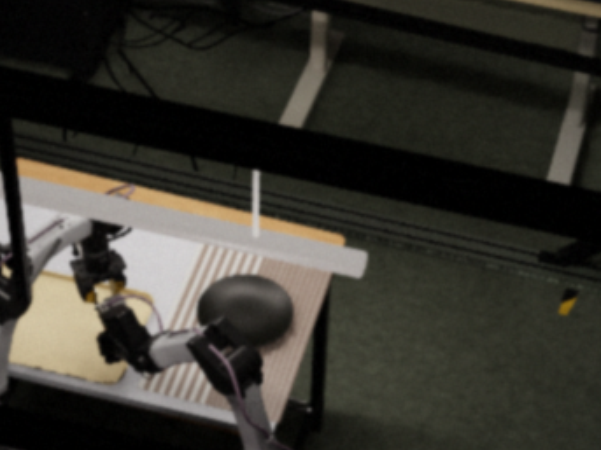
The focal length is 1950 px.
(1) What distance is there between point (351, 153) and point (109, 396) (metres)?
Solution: 1.30 m
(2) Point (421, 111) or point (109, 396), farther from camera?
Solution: point (421, 111)
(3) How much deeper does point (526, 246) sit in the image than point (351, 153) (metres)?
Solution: 2.38 m
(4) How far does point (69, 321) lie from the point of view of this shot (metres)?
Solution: 4.22 m
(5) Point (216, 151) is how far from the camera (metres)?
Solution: 2.96 m
